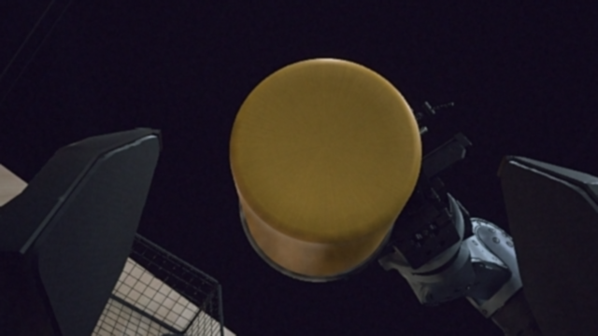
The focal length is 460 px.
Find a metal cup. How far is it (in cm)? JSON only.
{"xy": [296, 165], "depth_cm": 13.8}
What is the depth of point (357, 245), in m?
0.150
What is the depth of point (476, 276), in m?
0.355
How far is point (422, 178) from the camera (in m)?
0.266
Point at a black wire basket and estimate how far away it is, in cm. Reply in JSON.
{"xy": [135, 308], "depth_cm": 53.7}
